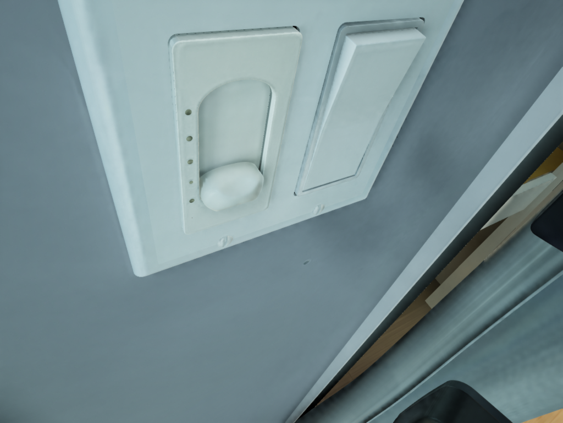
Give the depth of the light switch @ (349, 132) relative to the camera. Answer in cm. 12.9 centimetres.
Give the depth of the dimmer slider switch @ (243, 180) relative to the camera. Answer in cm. 11.3 centimetres.
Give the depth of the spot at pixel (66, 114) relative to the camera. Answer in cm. 8.1 centimetres.
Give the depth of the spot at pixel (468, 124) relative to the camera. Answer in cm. 19.2 centimetres.
